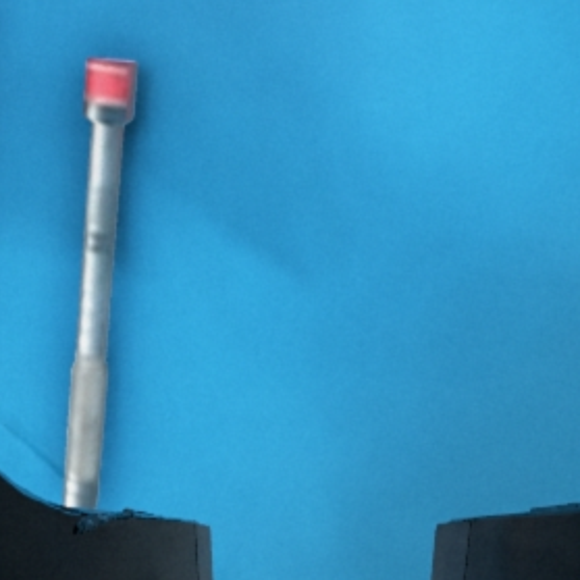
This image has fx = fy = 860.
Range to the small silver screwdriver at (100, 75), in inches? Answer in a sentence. From the lens, the small silver screwdriver at (100, 75) is about 5.8 inches away.
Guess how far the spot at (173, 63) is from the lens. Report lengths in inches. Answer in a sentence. In camera coordinates, the spot at (173, 63) has a depth of 6.1 inches.
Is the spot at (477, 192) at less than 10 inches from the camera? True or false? True
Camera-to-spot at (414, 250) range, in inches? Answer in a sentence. Along the camera's viewing axis, the spot at (414, 250) is 6.3 inches out.
